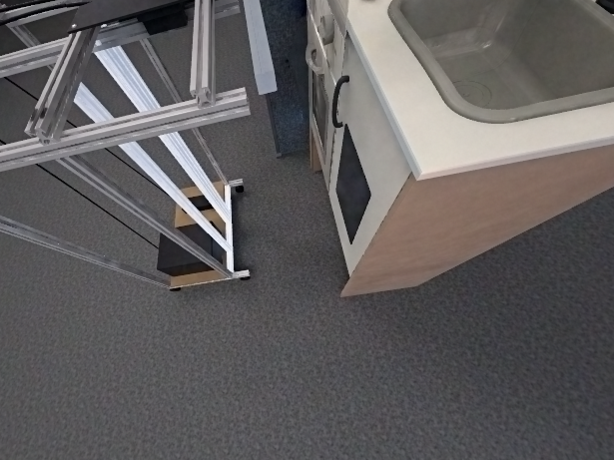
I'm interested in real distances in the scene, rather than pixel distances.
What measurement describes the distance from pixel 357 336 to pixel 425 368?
0.700 feet

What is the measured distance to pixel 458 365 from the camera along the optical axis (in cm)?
72.3

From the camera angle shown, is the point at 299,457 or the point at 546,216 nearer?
the point at 546,216

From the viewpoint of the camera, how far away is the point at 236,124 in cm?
124.9

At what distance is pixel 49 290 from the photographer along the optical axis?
819mm

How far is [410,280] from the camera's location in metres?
0.718

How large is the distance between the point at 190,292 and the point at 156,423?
44.0 cm

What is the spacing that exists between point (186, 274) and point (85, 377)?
544 mm

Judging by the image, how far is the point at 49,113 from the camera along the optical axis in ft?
0.726

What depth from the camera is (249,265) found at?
2.857 ft

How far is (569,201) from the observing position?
0.349 meters

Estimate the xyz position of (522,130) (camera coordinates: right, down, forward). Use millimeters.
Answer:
(173, -80, 223)

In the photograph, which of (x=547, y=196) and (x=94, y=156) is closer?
(x=547, y=196)

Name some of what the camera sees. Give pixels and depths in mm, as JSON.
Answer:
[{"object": "sink basin", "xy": [523, 70], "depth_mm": 342}, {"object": "oven door", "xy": [323, 120], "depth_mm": 609}]

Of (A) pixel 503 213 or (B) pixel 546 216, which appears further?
(B) pixel 546 216

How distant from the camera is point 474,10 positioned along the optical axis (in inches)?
14.29

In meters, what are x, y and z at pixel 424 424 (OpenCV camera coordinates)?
(0.326, 0.573, 0.650)

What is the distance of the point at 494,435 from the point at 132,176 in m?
1.769
